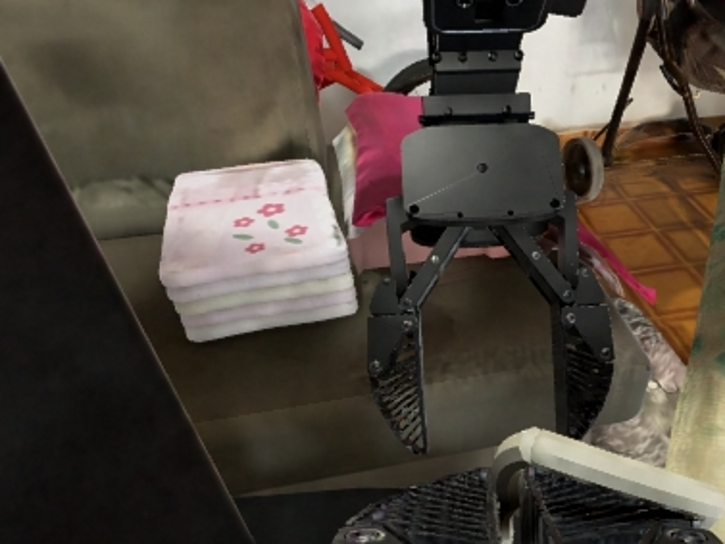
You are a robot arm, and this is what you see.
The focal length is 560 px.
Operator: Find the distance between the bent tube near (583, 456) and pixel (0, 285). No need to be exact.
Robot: Looks like 26 cm.
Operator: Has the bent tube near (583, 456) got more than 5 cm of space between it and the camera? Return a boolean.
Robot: true
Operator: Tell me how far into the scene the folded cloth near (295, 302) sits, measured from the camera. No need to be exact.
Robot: The camera is 88 cm from the folded cloth near (295, 302).
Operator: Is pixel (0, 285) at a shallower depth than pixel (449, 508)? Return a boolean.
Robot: false
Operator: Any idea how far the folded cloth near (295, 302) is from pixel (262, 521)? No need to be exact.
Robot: Estimated: 31 cm.
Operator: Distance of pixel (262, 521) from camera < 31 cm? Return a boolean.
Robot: false
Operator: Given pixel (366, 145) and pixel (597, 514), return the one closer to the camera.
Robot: Pixel (597, 514).
